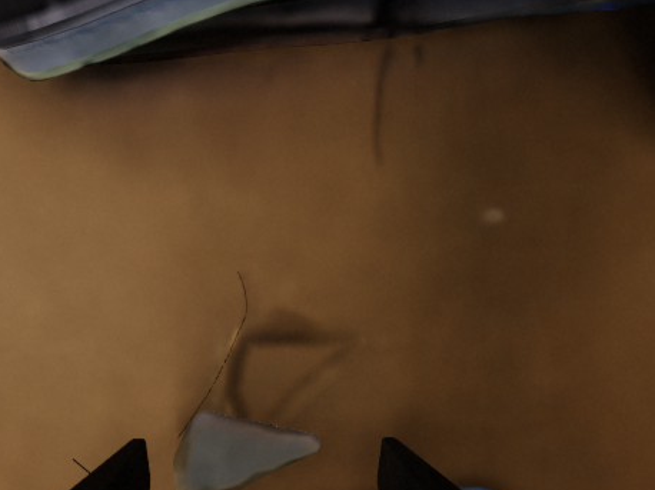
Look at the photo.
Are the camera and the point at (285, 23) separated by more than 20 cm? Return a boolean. False
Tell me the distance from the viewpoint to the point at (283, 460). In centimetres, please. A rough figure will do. Approximately 12 cm.
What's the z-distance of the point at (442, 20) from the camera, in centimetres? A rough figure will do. I'd estimate 13 cm.
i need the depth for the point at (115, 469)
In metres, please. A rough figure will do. Depth: 0.08 m.
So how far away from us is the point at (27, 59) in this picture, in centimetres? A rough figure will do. It's about 10 cm away.
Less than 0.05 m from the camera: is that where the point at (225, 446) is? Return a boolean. False
